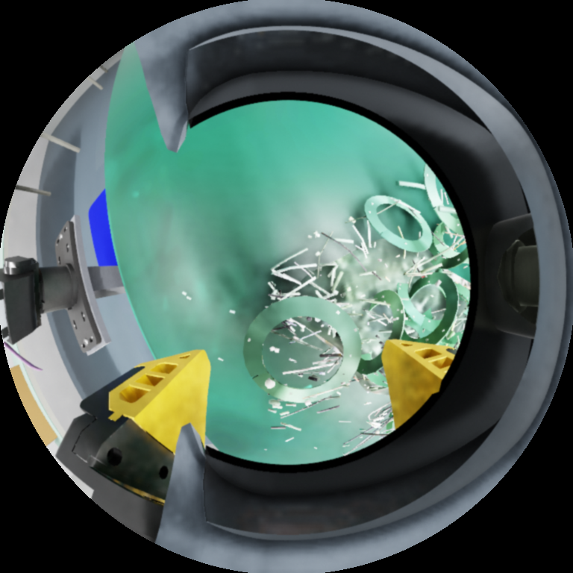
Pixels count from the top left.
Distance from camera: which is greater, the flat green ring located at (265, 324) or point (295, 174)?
point (295, 174)
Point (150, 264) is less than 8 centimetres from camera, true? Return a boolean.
false
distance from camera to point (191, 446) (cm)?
around 1 centimetre
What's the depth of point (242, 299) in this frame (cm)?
around 18 centimetres
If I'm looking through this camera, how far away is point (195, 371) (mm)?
around 81 millimetres
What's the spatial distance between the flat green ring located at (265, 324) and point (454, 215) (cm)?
around 20 centimetres
